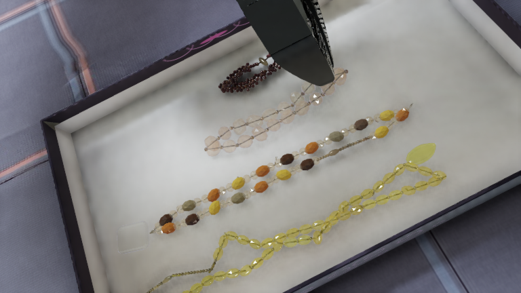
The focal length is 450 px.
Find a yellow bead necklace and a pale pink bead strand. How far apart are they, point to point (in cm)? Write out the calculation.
Yellow bead necklace: pixel (277, 243), depth ≈ 27.3 cm
Pale pink bead strand: pixel (271, 119), depth ≈ 30.7 cm
Offset in the image plane ≈ 7.7 cm
Depth offset = 30.7 - 27.3 = 3.4 cm
Straight-line distance = √(offset in the image plane² + depth offset²) = √(7.7² + 3.4²) = 8.4 cm
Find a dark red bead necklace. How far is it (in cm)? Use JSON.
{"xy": [223, 88], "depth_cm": 33.5}
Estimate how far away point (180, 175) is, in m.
0.317
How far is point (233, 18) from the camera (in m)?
0.371
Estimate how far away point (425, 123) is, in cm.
29.4
